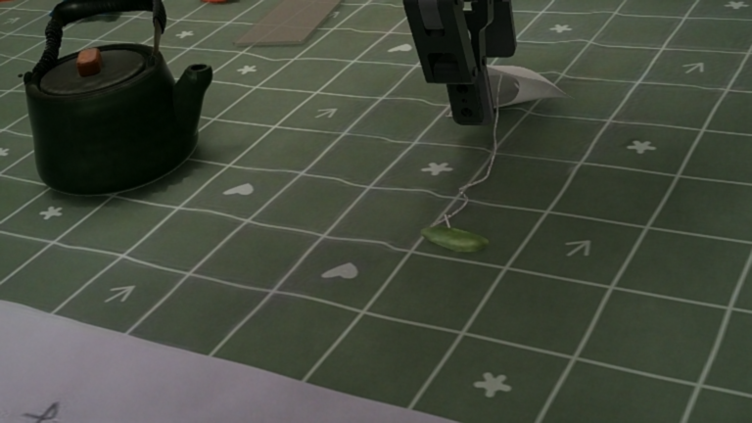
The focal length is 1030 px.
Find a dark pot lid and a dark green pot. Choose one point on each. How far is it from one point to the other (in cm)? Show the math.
Dark pot lid: at (76, 74), depth ~ 57.4 cm
Dark green pot: at (146, 140), depth ~ 56.7 cm
Difference across the image ~ 5.5 cm
Depth difference = 57.4 - 56.7 = 0.7 cm
Straight-line distance = sqrt(difference across the image**2 + depth difference**2) = sqrt(5.5**2 + 0.7**2) = 5.5 cm
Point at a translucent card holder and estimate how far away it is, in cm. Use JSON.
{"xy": [303, 23], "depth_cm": 76.0}
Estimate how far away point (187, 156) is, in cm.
59.0
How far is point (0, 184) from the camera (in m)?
0.612
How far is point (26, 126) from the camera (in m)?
0.680
